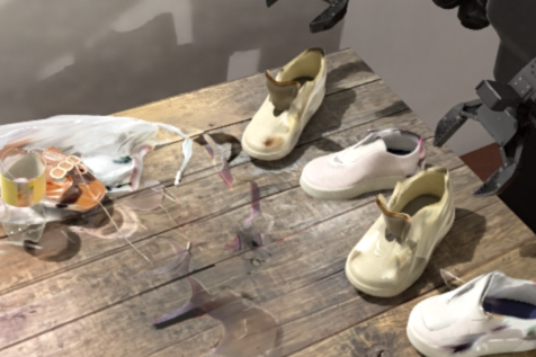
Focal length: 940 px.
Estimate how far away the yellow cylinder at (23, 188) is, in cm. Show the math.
True size ≈ 15.1 cm
Edges: (23, 150), (23, 242)
Size in the image = 242 - 150 = 92 px
Depth = focal length * true size / size in the image = 940 * 15.1 / 92 = 154.3 cm
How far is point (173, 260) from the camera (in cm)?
156.4
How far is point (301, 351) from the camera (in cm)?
147.2
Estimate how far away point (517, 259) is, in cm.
171.8
